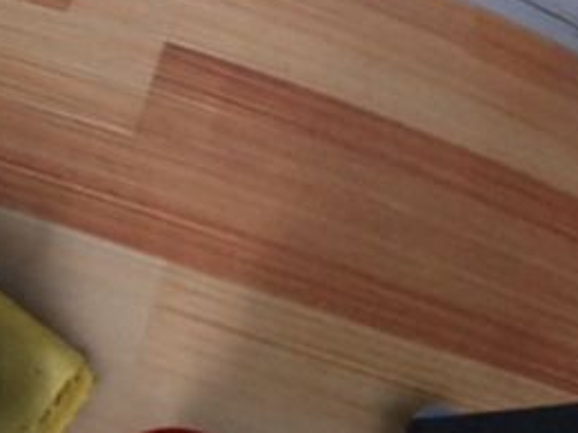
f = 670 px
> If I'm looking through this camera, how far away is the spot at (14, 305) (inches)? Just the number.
6.6
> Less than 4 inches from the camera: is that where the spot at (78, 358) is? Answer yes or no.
No.
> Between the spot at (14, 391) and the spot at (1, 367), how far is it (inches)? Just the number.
0.3
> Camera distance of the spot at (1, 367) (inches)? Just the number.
6.3
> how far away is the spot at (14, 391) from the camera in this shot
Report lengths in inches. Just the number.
6.3
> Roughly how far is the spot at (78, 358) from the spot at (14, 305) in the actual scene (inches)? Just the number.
0.9
